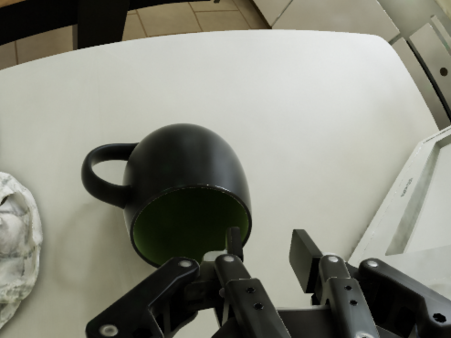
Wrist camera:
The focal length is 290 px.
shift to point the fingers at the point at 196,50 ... 56 millimeters to the left and 159 millimeters up
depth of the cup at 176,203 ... 300 millimeters
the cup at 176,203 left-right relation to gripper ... left
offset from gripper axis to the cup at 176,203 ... 69 millimeters to the left and 18 millimeters down
